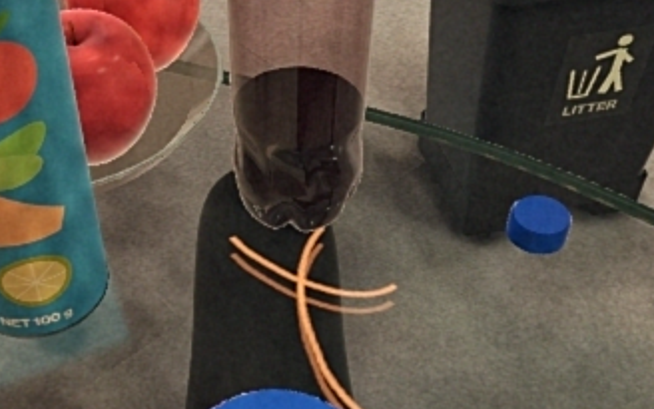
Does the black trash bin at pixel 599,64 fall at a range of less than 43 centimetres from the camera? nope
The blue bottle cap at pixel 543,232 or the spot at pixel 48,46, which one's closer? the spot at pixel 48,46
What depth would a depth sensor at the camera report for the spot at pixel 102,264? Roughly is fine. 45 centimetres
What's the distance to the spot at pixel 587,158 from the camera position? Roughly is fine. 100 centimetres
